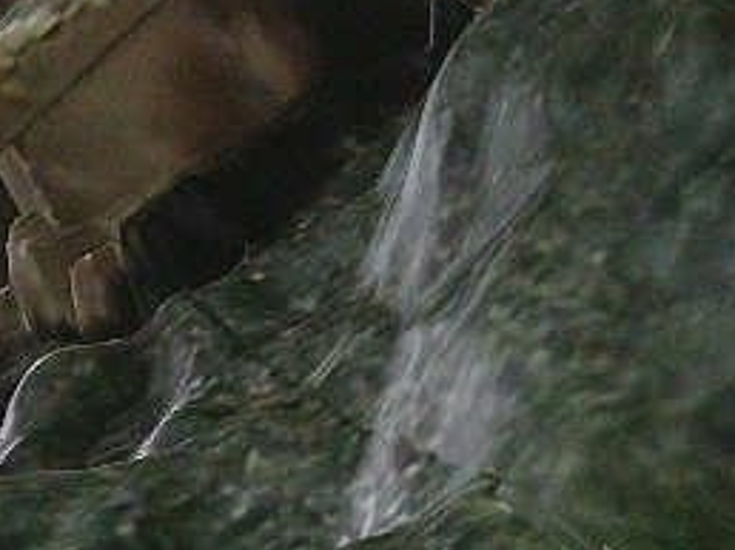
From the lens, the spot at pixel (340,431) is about 21.9 inches away.
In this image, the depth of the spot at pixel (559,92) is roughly 20.8 inches.
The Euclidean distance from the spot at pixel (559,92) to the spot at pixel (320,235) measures 7.3 inches.
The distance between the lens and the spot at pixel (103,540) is 21.5 inches.
